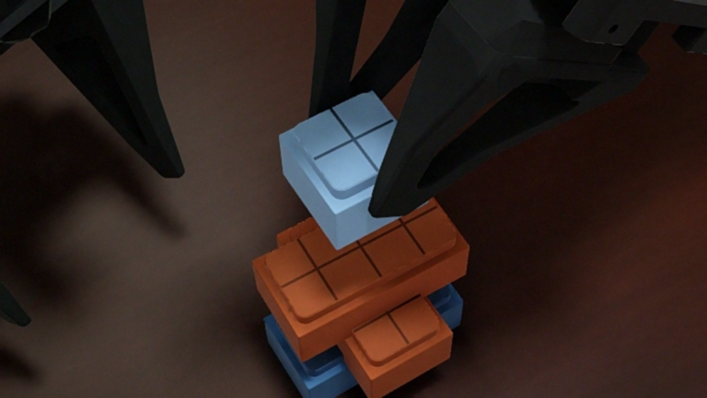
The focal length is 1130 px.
1. What is the depth value of the surface at [309, 259] (centimetres)? Return JSON.
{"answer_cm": 35.8}
2. Quick one: the surface at [201, 57] or the light blue square brick at [322, 153], which is farther out from the camera? Return JSON.
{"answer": "surface at [201, 57]"}
3. What distance is the surface at [454, 330] from the camera at (centimetres)? Return JSON.
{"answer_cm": 41.3}
4. If you measured straight from the orange long brick at [370, 345] to the surface at [309, 259] with a ruler, what would you get (centimetres)? Return JSON.
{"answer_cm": 3.4}
5. how far is the light blue square brick at [322, 153] from the surface at [140, 112] in real life
Measure in centimetres. Return JSON.
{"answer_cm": 9.3}
